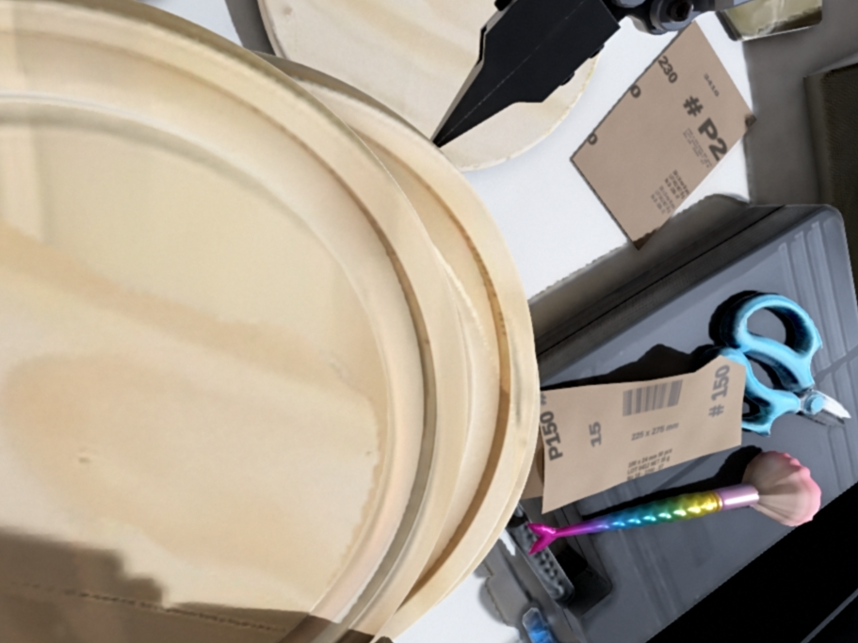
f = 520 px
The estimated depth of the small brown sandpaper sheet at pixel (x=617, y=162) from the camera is 13.6 in.
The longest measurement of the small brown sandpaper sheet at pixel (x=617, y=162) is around 5.0 in.
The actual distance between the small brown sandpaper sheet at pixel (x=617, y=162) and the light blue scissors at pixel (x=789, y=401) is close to 7.7 in.
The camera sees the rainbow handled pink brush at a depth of 12.9 in.
